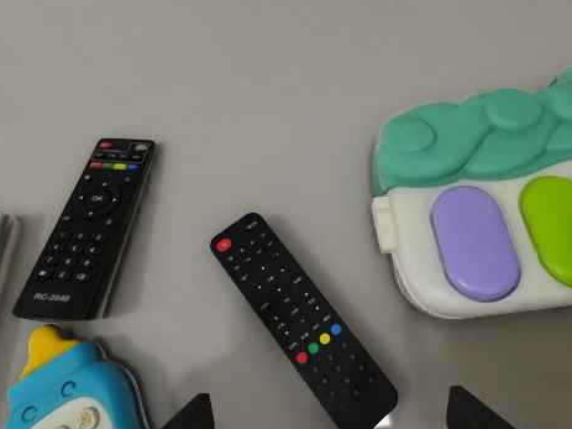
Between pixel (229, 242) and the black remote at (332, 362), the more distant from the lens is pixel (229, 242).
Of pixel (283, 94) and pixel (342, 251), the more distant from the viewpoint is pixel (283, 94).
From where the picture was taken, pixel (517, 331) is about 21.0 centimeters away.
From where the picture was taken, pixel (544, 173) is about 22.3 centimeters away.
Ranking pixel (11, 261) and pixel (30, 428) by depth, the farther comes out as pixel (11, 261).
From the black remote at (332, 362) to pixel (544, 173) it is 19.2 centimeters.
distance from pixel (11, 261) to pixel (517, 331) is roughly 35.6 centimeters
